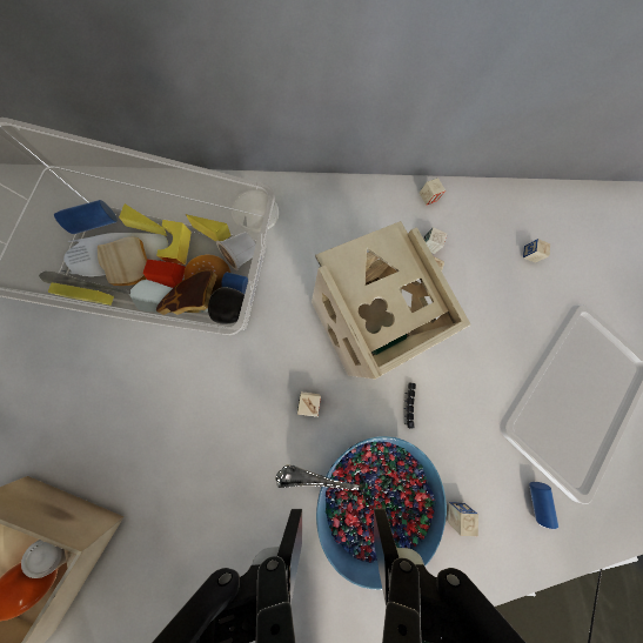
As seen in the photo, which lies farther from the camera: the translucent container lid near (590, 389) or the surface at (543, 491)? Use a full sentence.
Depth comparison of the translucent container lid near (590, 389) and the surface at (543, 491): the farther is the translucent container lid near (590, 389).
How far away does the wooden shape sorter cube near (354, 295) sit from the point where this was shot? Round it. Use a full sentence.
Seen from the camera, the wooden shape sorter cube near (354, 295) lies at a depth of 28 cm.
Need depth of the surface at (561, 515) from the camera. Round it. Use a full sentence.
In this image, the depth of the surface at (561, 515) is roughly 37 cm.
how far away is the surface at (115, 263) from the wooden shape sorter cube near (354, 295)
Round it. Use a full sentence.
The straight-line distance between the wooden shape sorter cube near (354, 295) and the surface at (115, 263) is 36 cm.
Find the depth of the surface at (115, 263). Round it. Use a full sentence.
The range from the camera to the surface at (115, 263) is 37 cm.
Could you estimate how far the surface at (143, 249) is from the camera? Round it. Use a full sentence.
By my estimate, the surface at (143, 249) is 39 cm from the camera.
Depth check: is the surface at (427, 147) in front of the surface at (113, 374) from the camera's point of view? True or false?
false
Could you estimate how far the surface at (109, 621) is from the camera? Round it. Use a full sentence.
The estimated depth of the surface at (109, 621) from the camera is 30 cm.
